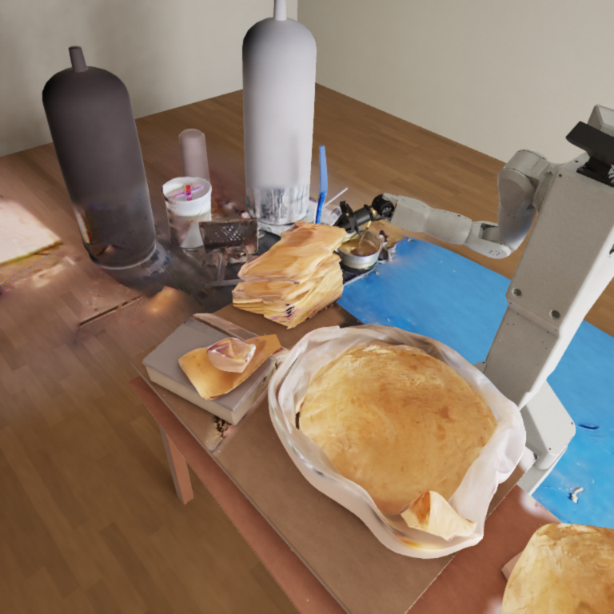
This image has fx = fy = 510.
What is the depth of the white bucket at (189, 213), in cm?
336.2
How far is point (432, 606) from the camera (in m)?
1.224
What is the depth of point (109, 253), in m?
3.150
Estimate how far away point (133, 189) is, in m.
2.955
